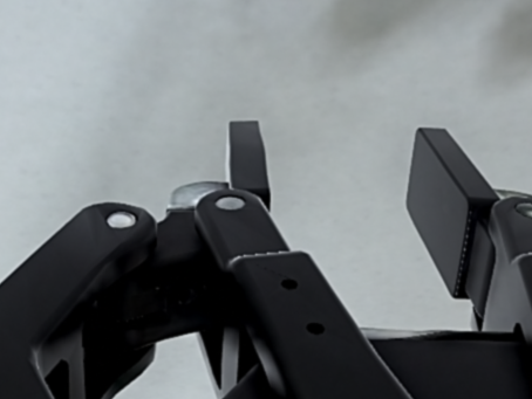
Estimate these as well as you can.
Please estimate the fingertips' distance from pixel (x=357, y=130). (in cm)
Estimated at 3.8 centimetres.
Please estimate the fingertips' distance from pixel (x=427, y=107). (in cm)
Estimated at 4.4 centimetres.
